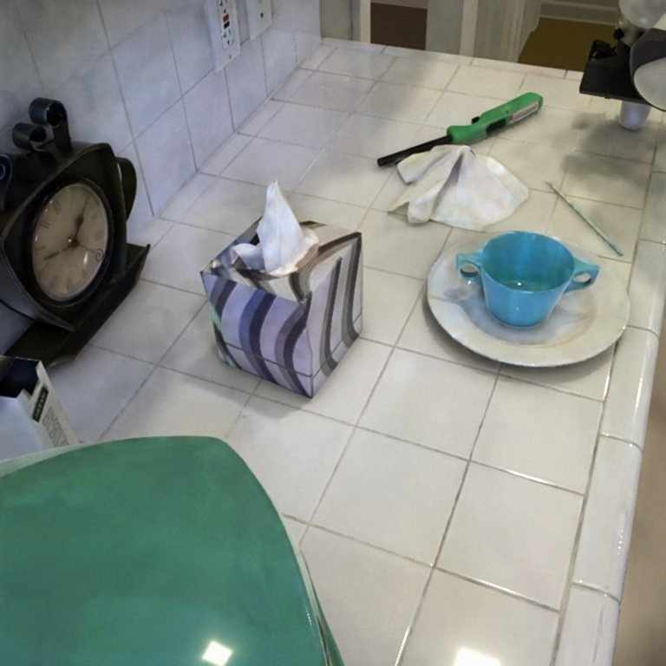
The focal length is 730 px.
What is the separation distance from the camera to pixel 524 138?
1.056 m

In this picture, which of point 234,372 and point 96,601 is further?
point 234,372

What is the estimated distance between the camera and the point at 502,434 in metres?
0.691

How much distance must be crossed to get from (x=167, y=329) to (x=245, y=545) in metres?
0.466

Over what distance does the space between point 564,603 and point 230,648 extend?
1.111 feet

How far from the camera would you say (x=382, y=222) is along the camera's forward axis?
36.57 inches

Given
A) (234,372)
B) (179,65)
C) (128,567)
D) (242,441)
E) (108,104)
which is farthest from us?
(179,65)

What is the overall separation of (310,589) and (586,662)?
26.9cm

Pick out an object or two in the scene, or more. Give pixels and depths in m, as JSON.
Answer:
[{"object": "green handled gas lighter", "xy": [480, 124], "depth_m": 1.045}, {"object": "crumpled napkin", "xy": [464, 173], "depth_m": 0.958}, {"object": "striped tissue box", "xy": [323, 314], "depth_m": 0.678}]

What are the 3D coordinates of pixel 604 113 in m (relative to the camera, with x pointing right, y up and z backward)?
(0.407, 0.329, -1.097)

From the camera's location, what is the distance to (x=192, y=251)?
90.2cm

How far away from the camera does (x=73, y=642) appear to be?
0.327 meters

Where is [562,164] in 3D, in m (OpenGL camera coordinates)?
(0.315, 0.231, -1.005)

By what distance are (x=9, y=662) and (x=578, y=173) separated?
0.895 meters

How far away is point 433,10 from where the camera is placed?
7.486ft

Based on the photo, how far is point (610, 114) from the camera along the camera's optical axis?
3.585 feet

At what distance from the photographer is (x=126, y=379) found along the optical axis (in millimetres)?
758

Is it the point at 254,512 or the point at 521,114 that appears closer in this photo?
the point at 254,512
